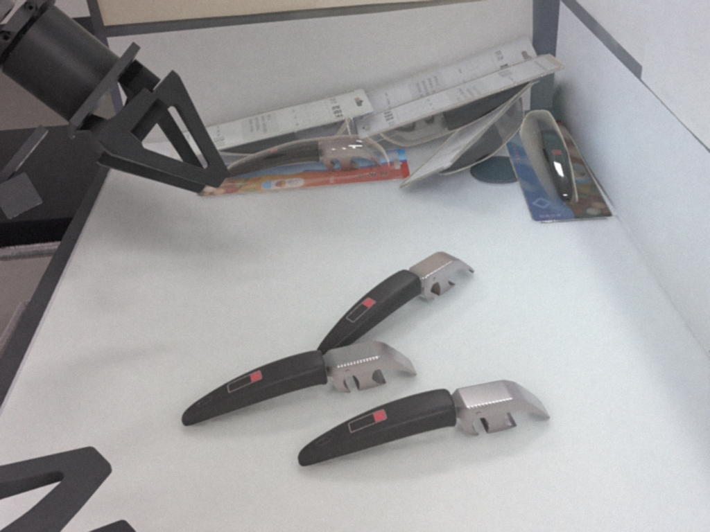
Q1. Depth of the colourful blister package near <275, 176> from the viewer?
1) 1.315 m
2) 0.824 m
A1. 2

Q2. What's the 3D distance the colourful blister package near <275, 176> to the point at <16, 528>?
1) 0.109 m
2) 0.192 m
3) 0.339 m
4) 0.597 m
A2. 4

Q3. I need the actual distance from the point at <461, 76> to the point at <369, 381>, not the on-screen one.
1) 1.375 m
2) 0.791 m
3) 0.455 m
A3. 3

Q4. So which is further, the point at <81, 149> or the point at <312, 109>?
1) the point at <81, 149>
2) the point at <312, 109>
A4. 1

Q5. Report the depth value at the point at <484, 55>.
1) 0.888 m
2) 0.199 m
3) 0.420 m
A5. 1

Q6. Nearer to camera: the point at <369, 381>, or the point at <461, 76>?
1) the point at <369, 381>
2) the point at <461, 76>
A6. 1

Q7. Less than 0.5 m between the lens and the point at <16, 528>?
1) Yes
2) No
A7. 1

